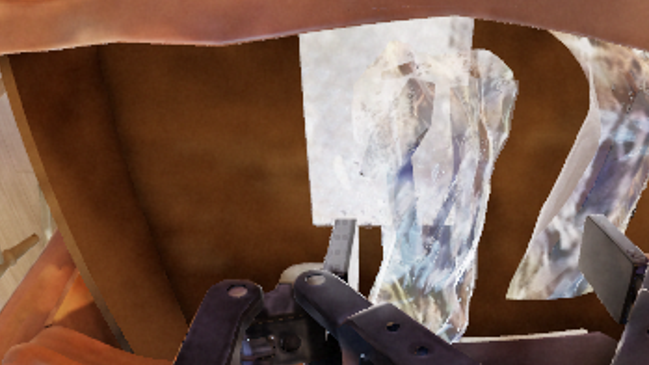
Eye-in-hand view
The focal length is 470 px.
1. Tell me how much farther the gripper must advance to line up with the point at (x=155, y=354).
75 mm
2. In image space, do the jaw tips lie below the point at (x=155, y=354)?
no
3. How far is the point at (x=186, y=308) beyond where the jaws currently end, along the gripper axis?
128 mm
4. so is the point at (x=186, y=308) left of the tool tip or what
yes
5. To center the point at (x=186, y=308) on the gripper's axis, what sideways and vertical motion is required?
184 mm left, 131 mm down
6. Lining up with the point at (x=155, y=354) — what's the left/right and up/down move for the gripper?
190 mm left, 136 mm down
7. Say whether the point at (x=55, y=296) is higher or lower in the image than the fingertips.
lower
